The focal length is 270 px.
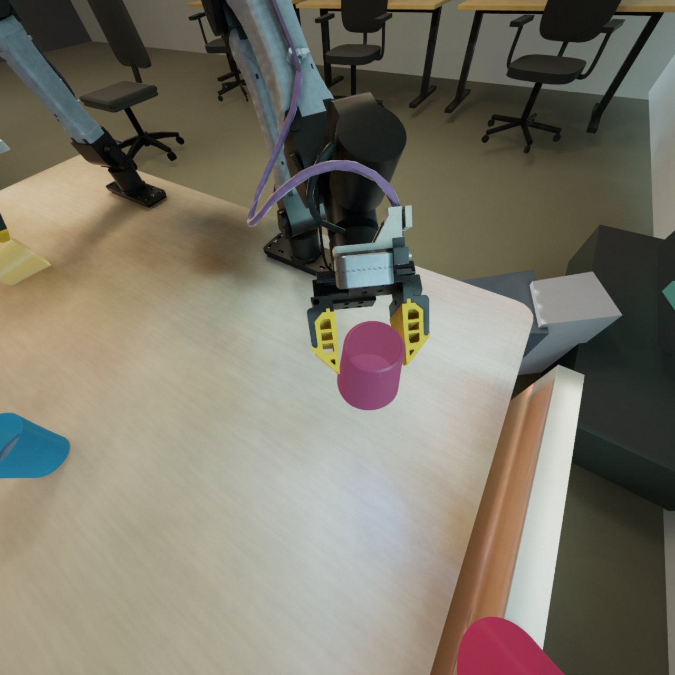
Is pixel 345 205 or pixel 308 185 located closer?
pixel 308 185

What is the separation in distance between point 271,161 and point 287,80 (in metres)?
0.08

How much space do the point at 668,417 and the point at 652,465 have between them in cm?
17.5

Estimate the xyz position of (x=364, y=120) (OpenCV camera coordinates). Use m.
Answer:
(0.022, -0.172, 0.215)

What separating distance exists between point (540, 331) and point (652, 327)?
0.55 m

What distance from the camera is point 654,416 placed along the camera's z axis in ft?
2.78

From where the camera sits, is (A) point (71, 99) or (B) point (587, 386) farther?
(B) point (587, 386)

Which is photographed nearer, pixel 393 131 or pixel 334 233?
pixel 393 131

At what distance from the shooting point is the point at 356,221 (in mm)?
283

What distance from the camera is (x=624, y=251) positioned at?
4.094 ft

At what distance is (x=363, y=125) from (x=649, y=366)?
131.2 centimetres

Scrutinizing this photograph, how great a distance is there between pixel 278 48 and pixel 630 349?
136.2 cm

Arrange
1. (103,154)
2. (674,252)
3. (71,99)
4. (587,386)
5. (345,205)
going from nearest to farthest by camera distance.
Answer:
(345,205), (71,99), (103,154), (587,386), (674,252)

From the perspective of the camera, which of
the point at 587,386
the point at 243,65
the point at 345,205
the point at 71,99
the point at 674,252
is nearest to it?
the point at 345,205

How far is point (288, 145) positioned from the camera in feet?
1.00

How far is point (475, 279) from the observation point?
1013mm

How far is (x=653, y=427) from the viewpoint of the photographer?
829 mm

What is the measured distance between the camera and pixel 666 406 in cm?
86.0

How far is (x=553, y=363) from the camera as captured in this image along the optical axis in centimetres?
113.0

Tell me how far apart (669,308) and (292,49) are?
53.60 inches

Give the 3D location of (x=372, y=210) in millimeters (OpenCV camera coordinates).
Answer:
(37, -135, 288)

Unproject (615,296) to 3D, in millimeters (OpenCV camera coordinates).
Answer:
(1140, -168, 1111)

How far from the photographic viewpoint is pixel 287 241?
24.23 inches
